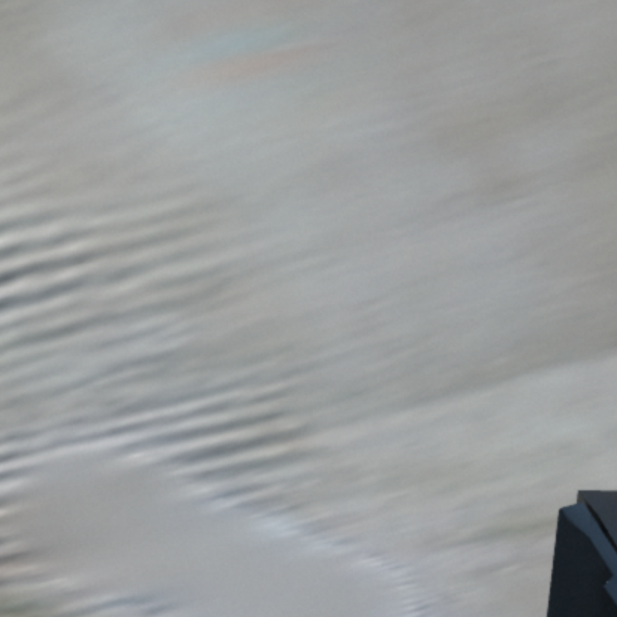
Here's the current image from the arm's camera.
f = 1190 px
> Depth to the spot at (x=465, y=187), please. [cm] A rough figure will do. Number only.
21
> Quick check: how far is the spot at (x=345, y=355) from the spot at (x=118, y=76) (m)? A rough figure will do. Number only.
0.07
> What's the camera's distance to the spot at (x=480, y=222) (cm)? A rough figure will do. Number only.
21
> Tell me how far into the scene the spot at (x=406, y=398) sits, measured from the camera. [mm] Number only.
227
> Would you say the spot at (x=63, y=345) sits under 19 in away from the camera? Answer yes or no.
Yes
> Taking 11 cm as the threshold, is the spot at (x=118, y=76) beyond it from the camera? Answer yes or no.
Yes
